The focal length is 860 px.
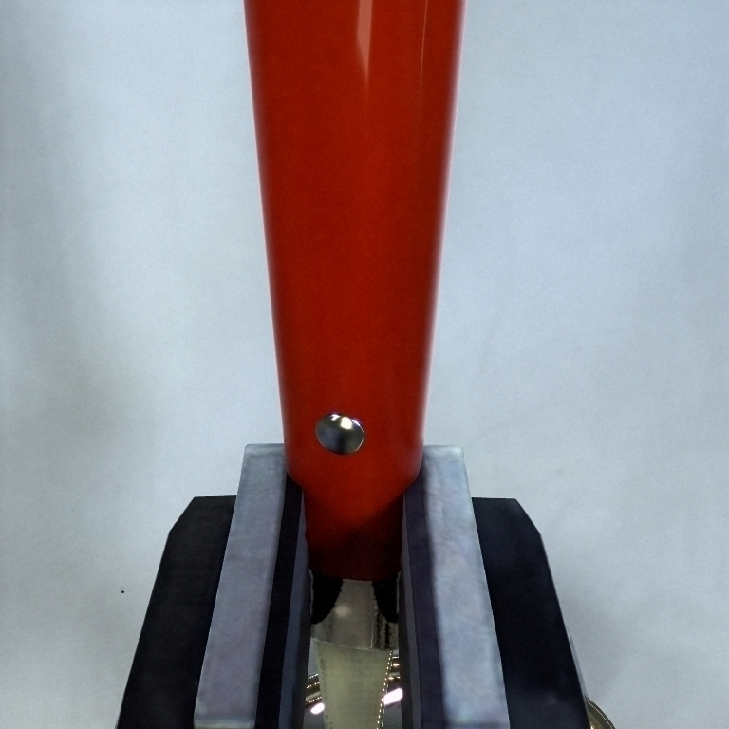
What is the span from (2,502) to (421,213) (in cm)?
17.7

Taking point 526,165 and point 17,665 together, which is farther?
point 17,665

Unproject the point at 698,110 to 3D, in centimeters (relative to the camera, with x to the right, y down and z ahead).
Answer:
(6.3, -4.8, 16.2)

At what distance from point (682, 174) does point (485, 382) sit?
0.196 feet

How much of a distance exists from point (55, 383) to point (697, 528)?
0.160 meters

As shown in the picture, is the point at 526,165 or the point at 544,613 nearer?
the point at 544,613

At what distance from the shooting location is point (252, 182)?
169 millimetres

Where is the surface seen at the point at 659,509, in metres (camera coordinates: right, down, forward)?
(0.074, 0.036, 0.216)

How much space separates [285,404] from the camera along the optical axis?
82mm

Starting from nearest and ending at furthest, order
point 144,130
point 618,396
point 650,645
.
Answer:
point 144,130, point 618,396, point 650,645

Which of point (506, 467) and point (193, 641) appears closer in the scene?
point (193, 641)

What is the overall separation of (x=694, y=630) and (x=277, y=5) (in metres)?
0.227

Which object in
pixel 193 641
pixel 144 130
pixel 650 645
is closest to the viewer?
pixel 193 641

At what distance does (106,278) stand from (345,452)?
115 millimetres

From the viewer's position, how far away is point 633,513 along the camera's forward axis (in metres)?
0.217

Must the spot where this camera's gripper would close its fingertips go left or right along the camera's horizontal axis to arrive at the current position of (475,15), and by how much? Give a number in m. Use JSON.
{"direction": "right", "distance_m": 0.021}

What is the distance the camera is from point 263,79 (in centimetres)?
6.4

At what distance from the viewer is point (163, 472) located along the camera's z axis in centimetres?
20.8

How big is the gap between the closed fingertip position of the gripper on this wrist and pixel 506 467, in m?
0.115

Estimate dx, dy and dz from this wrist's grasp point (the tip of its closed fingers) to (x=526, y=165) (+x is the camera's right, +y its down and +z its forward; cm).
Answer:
(3.3, -5.5, 6.8)

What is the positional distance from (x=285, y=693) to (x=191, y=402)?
0.133m

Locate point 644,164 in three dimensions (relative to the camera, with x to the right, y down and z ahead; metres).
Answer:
(0.054, -0.039, 0.168)

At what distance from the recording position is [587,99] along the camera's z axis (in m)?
0.161

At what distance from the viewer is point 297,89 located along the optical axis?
6.3 centimetres

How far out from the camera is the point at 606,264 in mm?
179

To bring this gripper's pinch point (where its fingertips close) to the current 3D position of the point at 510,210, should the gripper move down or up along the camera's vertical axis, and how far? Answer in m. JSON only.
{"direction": "up", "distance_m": 0.047}

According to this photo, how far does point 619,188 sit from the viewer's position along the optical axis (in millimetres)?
170
